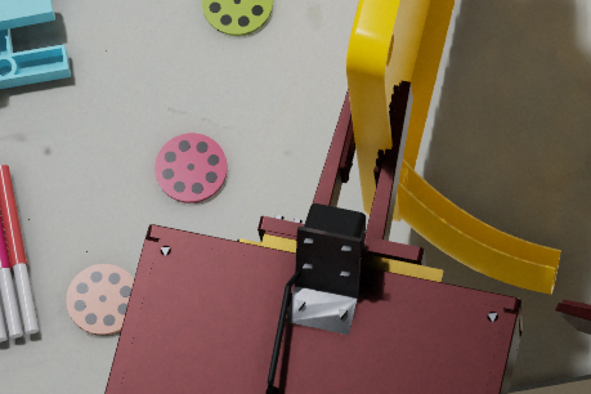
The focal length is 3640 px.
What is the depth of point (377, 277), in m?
1.52
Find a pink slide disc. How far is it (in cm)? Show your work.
Location: (193, 166)
Endpoints: (166, 193), (216, 143)
Size in pixels = √((216 − 166)² + (193 − 143)²) = 71 px
Actual size ≈ 3.4 cm
Depth = focal length × actual size / size in pixels = 3640 × 3.4 / 71 = 174.3 cm
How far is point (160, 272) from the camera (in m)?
1.53
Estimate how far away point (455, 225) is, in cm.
165.2
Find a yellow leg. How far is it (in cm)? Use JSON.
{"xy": [474, 238], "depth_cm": 165.3}
